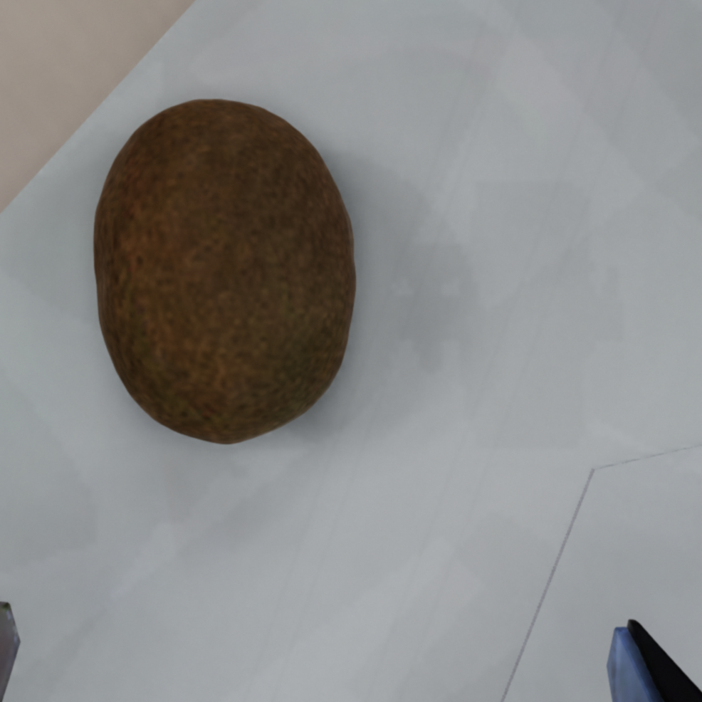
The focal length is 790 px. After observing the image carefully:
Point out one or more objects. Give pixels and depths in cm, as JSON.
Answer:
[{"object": "brown kiwi", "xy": [193, 238], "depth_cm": 14.3}]

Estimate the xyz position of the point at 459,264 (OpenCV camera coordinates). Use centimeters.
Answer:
(2.7, -2.1, 19.5)

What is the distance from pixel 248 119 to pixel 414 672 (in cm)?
14.3

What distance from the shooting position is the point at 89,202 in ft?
0.64

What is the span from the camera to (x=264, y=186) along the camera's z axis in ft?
0.48

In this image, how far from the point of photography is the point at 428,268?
0.20 meters

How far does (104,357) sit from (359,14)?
0.10 meters

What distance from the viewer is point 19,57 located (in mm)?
192

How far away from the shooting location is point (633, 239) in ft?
0.64

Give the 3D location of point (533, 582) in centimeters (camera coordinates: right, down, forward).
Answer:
(4.7, 5.9, 20.3)

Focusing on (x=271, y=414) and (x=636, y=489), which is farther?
(x=636, y=489)

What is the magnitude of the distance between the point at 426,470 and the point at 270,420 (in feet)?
0.18

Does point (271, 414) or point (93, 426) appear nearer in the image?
point (271, 414)

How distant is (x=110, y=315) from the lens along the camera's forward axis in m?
0.15

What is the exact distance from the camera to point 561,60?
0.19 metres

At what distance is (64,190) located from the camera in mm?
194
